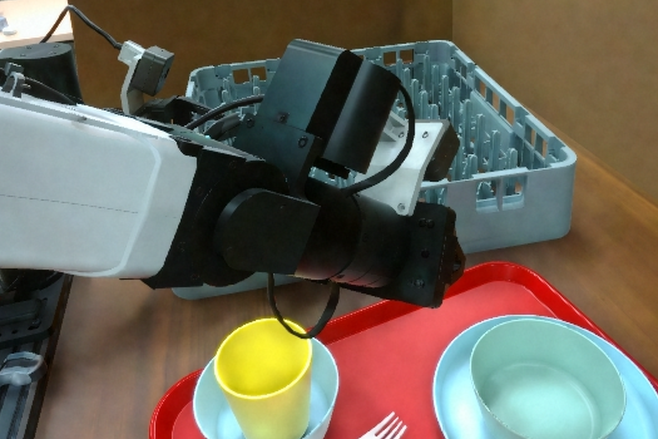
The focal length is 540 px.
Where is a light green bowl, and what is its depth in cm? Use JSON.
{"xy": [547, 389], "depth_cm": 47.7}
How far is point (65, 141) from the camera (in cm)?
16.9
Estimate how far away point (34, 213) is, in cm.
16.7
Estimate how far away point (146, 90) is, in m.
0.53
